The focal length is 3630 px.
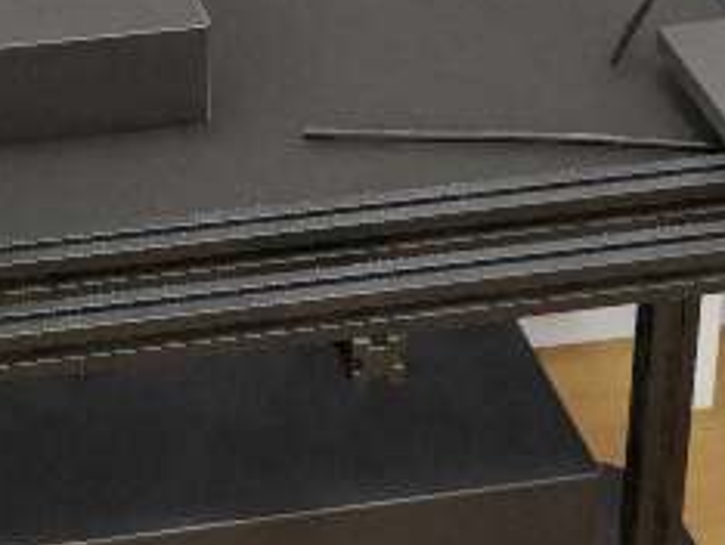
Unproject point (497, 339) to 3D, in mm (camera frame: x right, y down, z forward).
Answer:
(91, 45, 2453)

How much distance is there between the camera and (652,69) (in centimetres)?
228.4

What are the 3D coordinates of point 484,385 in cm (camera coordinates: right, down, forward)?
(8.1, 7.5, 240.5)

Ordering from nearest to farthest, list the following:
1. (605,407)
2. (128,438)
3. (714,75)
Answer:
(714,75) < (128,438) < (605,407)

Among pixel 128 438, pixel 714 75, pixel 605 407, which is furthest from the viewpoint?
pixel 605 407

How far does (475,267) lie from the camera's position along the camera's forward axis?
2.044 meters

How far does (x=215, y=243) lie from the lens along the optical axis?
205.3 centimetres

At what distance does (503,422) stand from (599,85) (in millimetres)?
245

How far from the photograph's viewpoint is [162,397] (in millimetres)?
2382

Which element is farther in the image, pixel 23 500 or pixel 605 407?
pixel 605 407

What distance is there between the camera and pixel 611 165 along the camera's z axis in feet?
7.158

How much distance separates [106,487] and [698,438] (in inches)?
43.36

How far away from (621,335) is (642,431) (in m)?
1.190

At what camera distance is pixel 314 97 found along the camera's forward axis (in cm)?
224.2

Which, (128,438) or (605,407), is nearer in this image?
(128,438)

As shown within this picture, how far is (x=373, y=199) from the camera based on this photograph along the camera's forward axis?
82.44 inches

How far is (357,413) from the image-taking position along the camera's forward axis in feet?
7.787

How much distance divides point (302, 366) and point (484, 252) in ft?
1.286

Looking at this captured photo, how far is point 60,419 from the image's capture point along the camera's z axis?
2.358 metres

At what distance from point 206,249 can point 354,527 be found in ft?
1.013

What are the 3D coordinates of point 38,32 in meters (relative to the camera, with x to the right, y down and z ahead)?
(-0.193, -0.143, 2.158)

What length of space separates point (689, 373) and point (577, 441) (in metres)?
0.169

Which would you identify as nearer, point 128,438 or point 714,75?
point 714,75
